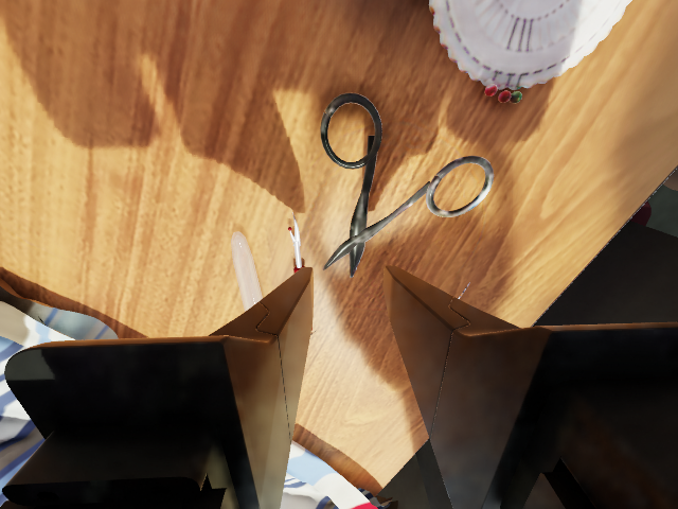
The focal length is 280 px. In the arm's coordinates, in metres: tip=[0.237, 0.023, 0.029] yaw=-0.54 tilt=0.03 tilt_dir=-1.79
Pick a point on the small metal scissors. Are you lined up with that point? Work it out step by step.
Small metal scissors: pixel (358, 245)
Going straight down, the gripper lands at: (343, 248)
Gap right in the image ≈ 0.007 m
Gap up in the image ≈ 0.002 m
Image right, in the arm's axes = (cos(yaw), sin(yaw)) = (cos(-0.54), sin(-0.54)) = (0.858, -0.514)
Image up, in the arm's axes = (-sin(yaw), cos(yaw)) = (0.514, 0.858)
Move = gap right × image right + gap up × image up = 0.007 × (0.858, -0.514) + 0.002 × (0.514, 0.858) = (0.007, -0.002) m
New position = tip + move = (0.237, 0.023) + (0.007, -0.002) = (0.244, 0.021) m
Distance to move = √(0.007² + (-0.002)²) = 0.007 m
Lined up (within 0.02 m)? 0.007 < 0.02, so yes
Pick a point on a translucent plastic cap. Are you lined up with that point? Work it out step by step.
Translucent plastic cap: pixel (247, 292)
Going straight down, the gripper lands at: (343, 248)
Gap right in the image ≈ -0.048 m
Gap up in the image ≈ -0.019 m
Image right, in the arm's axes = (cos(yaw), sin(yaw)) = (cos(-0.54), sin(-0.54)) = (0.858, -0.514)
Image up, in the arm's axes = (-sin(yaw), cos(yaw)) = (0.514, 0.858)
Move = gap right × image right + gap up × image up = -0.048 × (0.858, -0.514) + (-0.019) × (0.514, 0.858) = (-0.051, 0.008) m
New position = tip + move = (0.237, 0.023) + (-0.051, 0.008) = (0.186, 0.031) m
Distance to move = √((-0.051)² + 0.008²) = 0.052 m
Lined up (within 0.02 m)? 0.052 ≥ 0.02, so no
